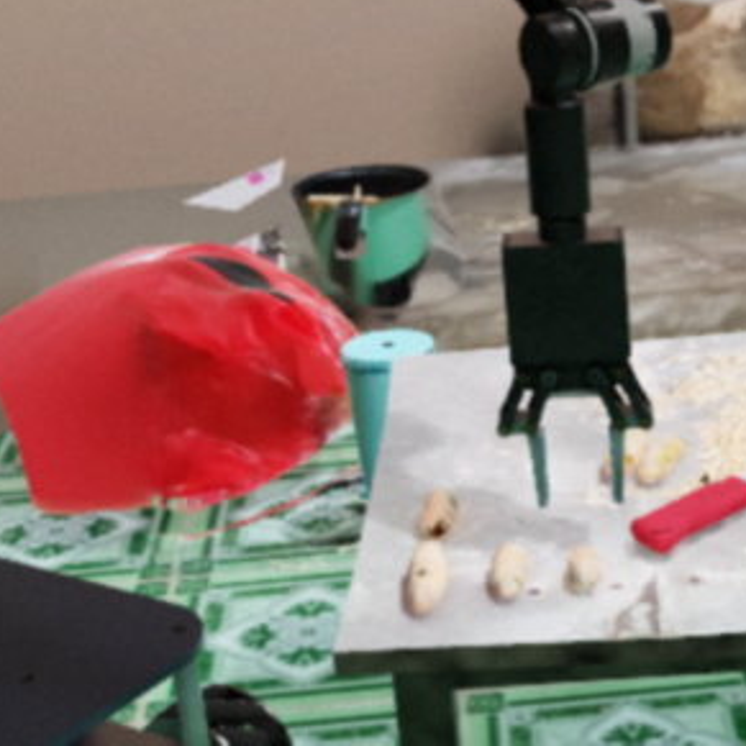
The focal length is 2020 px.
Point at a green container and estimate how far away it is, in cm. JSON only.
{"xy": [416, 249], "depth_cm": 283.1}
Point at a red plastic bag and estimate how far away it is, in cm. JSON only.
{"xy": [173, 419], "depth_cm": 238.9}
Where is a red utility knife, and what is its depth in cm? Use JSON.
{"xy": [688, 513], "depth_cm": 163.9}
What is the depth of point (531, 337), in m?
1.53
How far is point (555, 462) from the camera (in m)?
1.82
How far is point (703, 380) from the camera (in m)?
1.99
